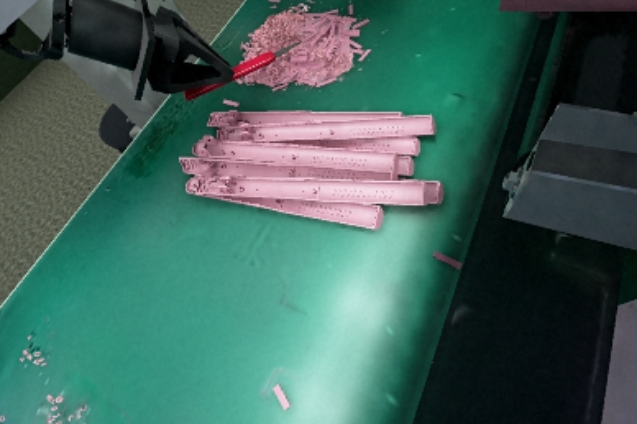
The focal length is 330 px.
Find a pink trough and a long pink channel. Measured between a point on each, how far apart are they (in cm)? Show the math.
Pink trough: at (273, 150), depth ≈ 43.3 cm
Long pink channel: at (378, 129), depth ≈ 42.8 cm
Difference across the image ≈ 14.1 cm
Depth difference = 43.3 - 42.8 = 0.5 cm
Distance = √(difference across the image² + depth difference²) = √(14.1² + 0.5²) = 14.1 cm
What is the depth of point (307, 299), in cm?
35.7
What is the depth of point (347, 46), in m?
0.52
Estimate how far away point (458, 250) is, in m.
0.35
